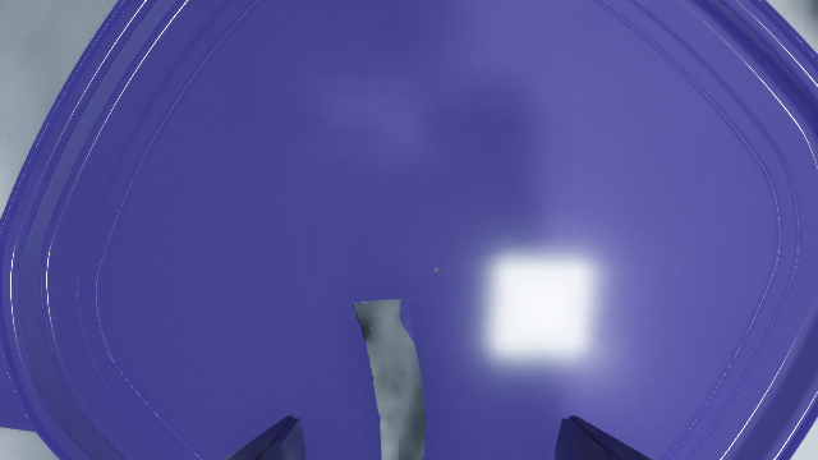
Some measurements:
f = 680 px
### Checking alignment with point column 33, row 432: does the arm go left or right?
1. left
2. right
1. left

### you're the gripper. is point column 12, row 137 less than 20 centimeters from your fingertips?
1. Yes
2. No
1. Yes

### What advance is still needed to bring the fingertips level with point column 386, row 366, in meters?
0.017 meters

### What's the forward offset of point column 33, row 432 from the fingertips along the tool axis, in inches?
0.6 inches

